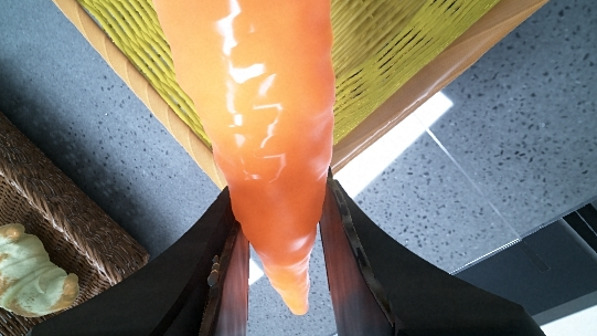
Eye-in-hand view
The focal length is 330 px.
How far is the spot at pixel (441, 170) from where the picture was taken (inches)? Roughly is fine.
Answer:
Roughly 8 in.
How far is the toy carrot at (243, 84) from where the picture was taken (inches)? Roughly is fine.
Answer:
Roughly 3 in.
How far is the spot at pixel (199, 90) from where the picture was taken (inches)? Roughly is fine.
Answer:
Roughly 3 in.
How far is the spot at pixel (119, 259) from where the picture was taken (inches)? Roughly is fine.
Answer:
Roughly 10 in.
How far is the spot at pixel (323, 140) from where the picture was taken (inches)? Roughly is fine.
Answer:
Roughly 3 in.
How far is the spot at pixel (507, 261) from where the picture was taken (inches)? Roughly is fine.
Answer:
Roughly 24 in.
